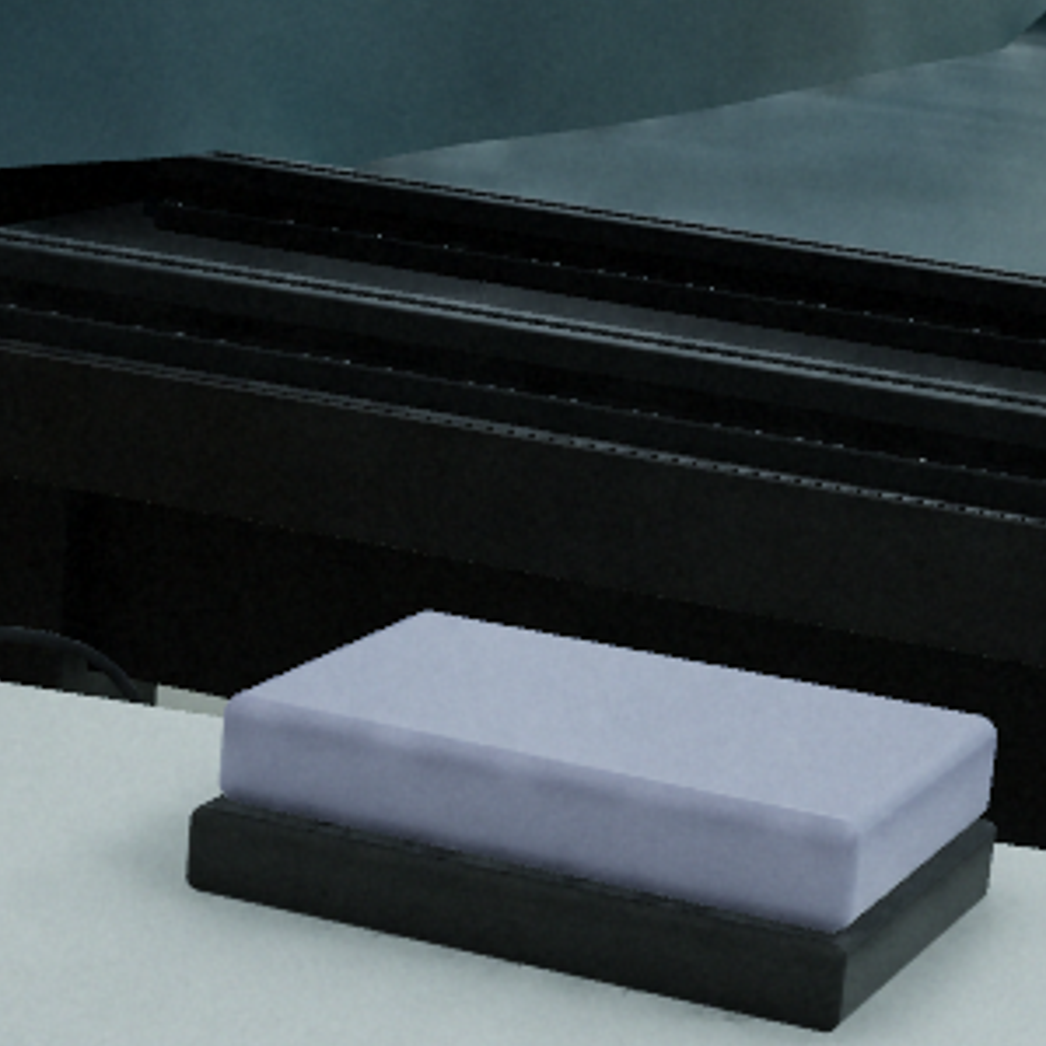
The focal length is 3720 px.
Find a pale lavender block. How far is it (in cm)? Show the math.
Pixel: (334, 760)
Endpoints: (220, 744), (985, 890)
Span in the image = √((985 − 220)² + (890 − 744)²) = 779 px
Physical span ≈ 10.7 cm
Distance = focal length × physical span / span in the image = 3720 × 10.7 / 779 = 51.1 cm
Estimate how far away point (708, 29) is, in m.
1.30
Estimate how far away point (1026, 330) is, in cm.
86.5
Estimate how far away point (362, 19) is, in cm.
105.6
